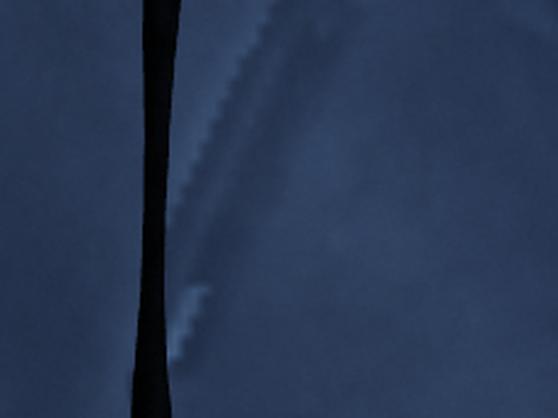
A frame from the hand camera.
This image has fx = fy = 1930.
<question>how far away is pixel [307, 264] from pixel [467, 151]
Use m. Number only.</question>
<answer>0.025</answer>
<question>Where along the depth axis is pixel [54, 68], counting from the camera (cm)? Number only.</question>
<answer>26.0</answer>
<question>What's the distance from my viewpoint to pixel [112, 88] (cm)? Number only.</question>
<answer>25.8</answer>
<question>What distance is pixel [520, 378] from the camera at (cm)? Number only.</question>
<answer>24.1</answer>
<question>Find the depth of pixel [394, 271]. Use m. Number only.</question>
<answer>0.246</answer>
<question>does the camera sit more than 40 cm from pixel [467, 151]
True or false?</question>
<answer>False.</answer>
